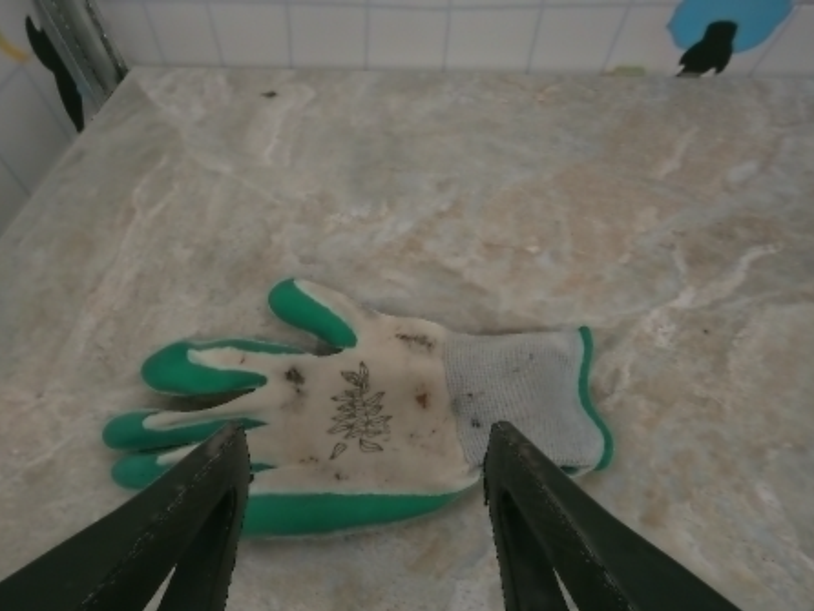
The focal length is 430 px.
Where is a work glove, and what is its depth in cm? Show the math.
Location: (375, 445)
Edge pixels: (109, 448), (592, 350)
Apparent size = √((592 − 109)² + (448 − 350)²) = 493 px
Real size ≈ 22.2 cm
Depth = focal length × real size ÷ apparent size = 430 × 22.2 ÷ 493 = 19.4 cm
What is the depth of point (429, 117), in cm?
34.3
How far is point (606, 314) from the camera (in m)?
0.239
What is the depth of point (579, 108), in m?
0.343
